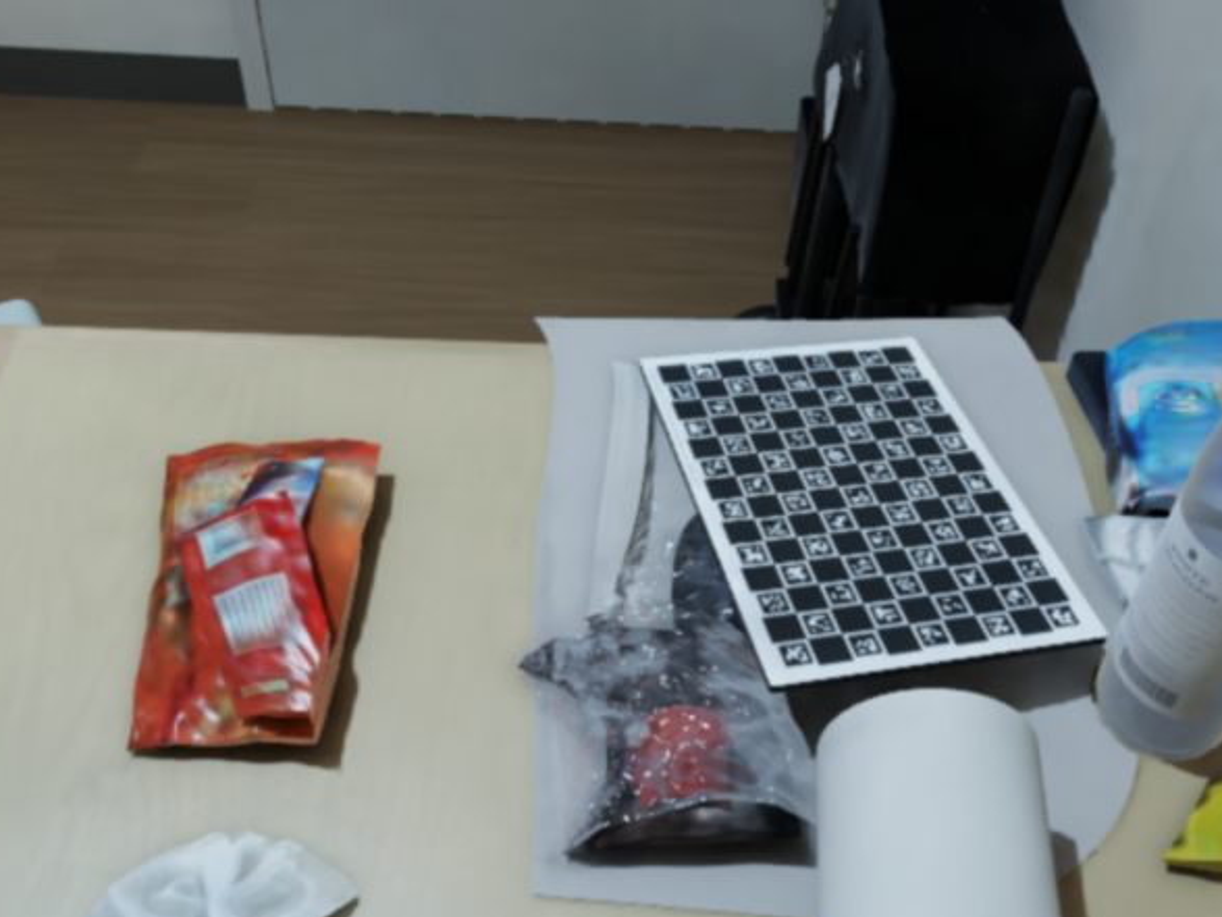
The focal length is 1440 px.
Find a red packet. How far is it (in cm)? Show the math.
Pixel: (258, 562)
Opposite edges: (206, 635), (319, 599)
Size in the image = sqrt((319 - 206)^2 + (635 - 599)^2) = 119 px
True size ≈ 6.4 cm
Depth = focal length * true size / size in the image = 1440 * 6.4 / 119 = 77.4 cm
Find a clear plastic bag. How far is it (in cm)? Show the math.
Pixel: (672, 708)
Opposite edges: (556, 736), (791, 716)
Size in the image = sqrt((791 - 556)^2 + (736 - 716)^2) = 236 px
True size ≈ 12.7 cm
Depth = focal length * true size / size in the image = 1440 * 12.7 / 236 = 77.5 cm
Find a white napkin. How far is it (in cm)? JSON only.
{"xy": [264, 895], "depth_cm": 69.6}
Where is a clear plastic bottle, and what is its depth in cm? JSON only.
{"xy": [1214, 633], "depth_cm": 72.1}
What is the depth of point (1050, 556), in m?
0.854
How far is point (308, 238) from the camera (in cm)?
221.4
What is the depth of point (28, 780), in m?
0.741
